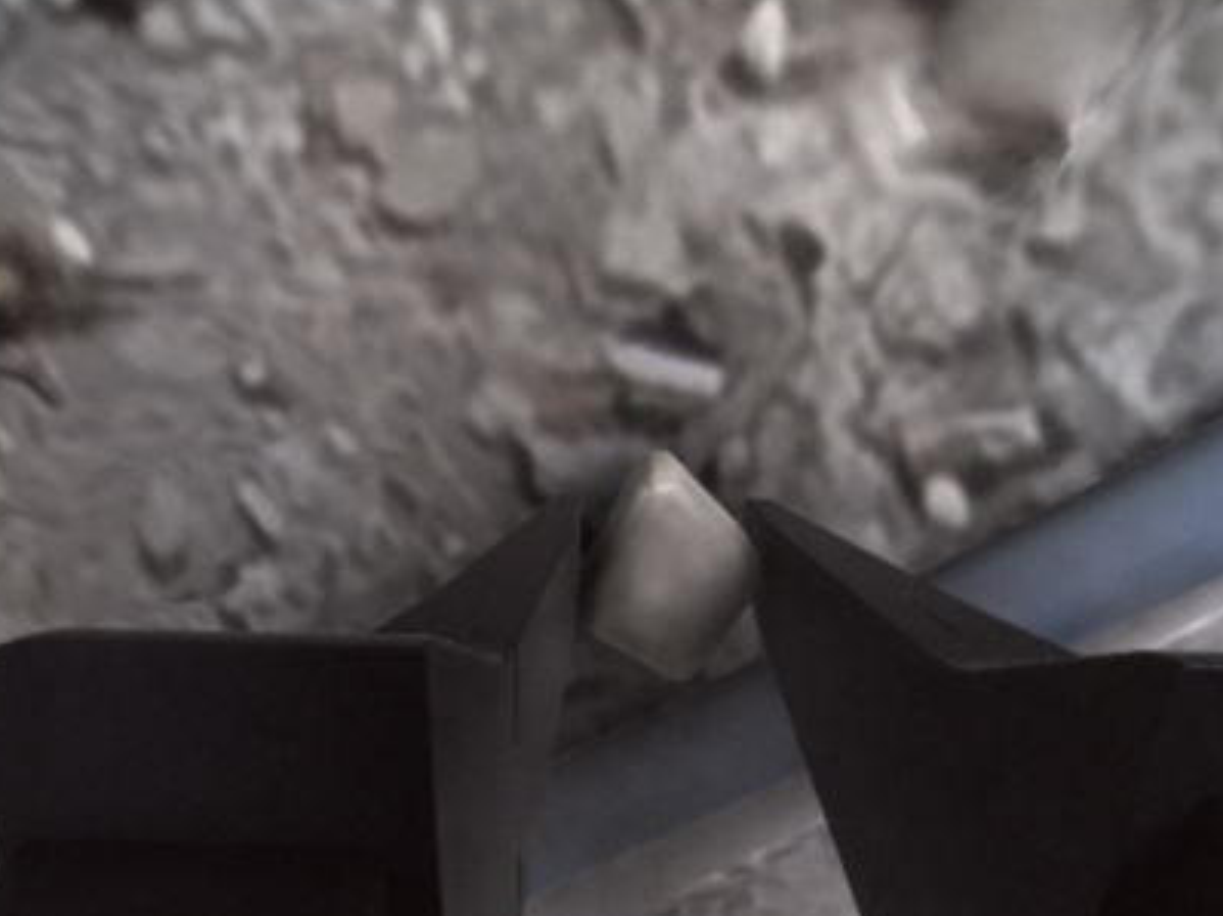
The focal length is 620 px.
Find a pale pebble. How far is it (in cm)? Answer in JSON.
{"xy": [657, 617], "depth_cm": 9.6}
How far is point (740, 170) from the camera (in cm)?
10.2
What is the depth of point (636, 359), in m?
0.110
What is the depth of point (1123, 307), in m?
0.106
